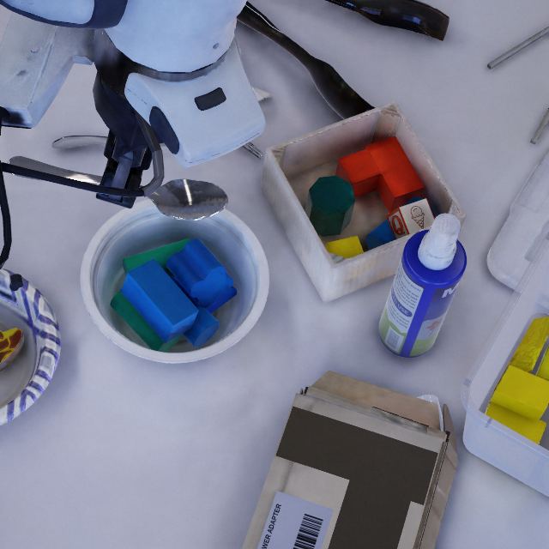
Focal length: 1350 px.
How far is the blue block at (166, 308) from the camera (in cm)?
110.0
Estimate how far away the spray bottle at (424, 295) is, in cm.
108.9
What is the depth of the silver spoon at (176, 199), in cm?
108.7
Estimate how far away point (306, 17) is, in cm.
132.9
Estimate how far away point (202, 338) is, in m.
1.129
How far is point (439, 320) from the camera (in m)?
1.104
